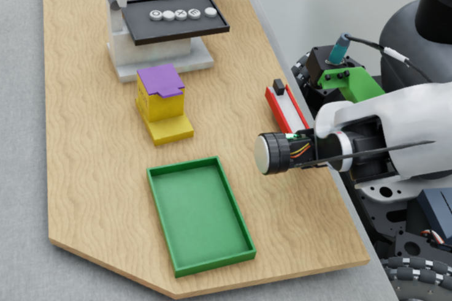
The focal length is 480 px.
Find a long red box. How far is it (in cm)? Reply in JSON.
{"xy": [284, 125], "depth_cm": 57.6}
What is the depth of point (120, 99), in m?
0.618
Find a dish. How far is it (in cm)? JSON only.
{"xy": [211, 241], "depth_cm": 49.8}
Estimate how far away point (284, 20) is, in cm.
146.9
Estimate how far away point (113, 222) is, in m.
0.503
